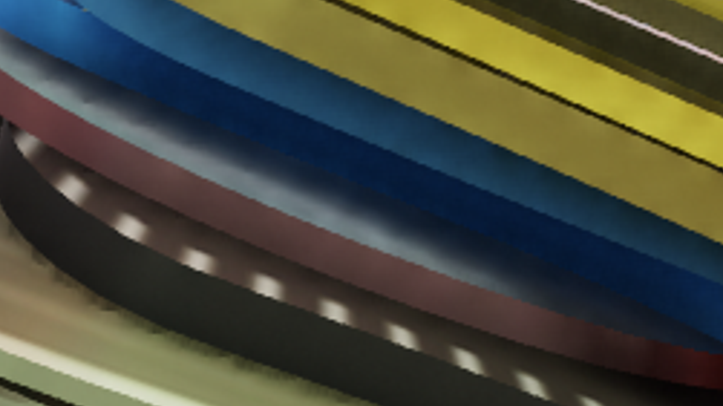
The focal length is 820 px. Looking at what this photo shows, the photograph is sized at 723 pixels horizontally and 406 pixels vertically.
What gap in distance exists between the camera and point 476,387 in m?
0.078

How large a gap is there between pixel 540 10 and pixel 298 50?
1.10 inches

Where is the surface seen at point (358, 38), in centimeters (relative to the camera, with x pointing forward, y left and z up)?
(7.6, 0.0, 1.5)

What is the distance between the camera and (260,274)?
7.9 cm

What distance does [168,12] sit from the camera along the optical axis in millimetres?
86

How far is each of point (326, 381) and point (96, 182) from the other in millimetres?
30

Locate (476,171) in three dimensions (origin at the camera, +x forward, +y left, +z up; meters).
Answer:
(0.088, -0.012, 0.003)

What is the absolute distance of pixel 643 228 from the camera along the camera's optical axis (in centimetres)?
8.9

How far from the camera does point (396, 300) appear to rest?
85mm

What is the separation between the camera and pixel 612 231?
8.9cm

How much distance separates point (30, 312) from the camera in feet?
0.239

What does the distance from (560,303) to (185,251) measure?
0.040 meters

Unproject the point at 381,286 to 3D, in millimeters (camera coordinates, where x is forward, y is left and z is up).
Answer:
(83, -2, -8)

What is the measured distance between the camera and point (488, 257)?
0.093 metres

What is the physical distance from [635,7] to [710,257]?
2.9cm

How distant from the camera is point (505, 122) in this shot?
76 mm
